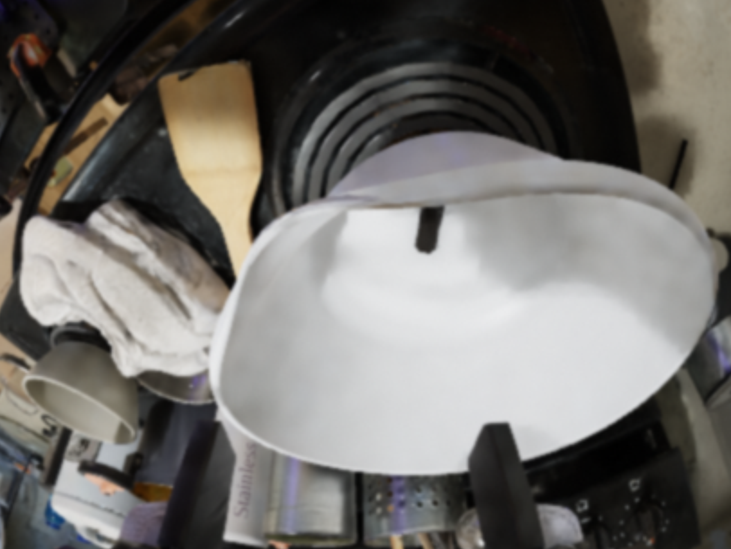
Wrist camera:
I want to know how far pixel <92, 258> is from the white cloth at <153, 303>. Use a full sentence.

The 3D distance between pixel <92, 258> and the white cloth at <153, 303> comes to 2.2 inches.

If I'm looking through this camera, how far away is pixel <195, 519>? Use a full sentence.

Pixel <195, 519> sits 2.5 inches from the camera.

As seen in the photo, which lies farther from the camera: pixel <490, 353> or the white cloth at <153, 303>? Use a full sentence.

Between pixel <490, 353> and the white cloth at <153, 303>, the one lying at greater depth is pixel <490, 353>.

Okay, the white mixing bowl at <425, 351> versus the black curved rail at <150, 26>: which one's closer to the camera? Use a full sentence.

For the white mixing bowl at <425, 351> versus the black curved rail at <150, 26>, closer to the camera is the black curved rail.

Say the depth of pixel <679, 476>. Use a full sentence.

The image puts pixel <679, 476> at a depth of 11.4 inches.

